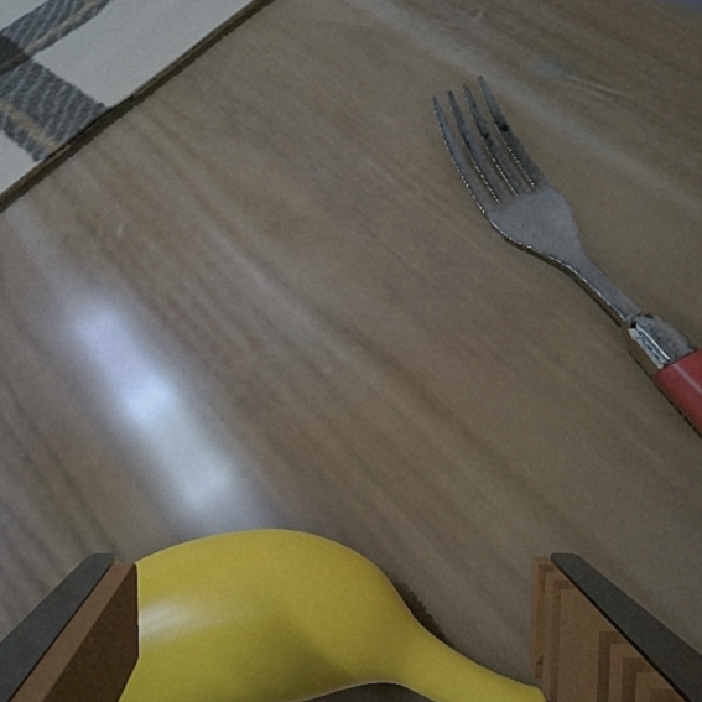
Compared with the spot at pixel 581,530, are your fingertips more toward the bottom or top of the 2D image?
bottom
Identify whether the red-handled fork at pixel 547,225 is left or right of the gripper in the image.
right
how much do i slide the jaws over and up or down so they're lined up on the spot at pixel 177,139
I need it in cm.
5.6 to the left, 11.0 up
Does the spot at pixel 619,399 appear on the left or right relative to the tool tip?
right
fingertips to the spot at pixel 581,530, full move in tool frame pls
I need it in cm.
6.5 to the right, 1.4 down, 5.5 forward
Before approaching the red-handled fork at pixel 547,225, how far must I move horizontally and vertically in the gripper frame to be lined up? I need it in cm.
7.3 to the right, 6.8 up
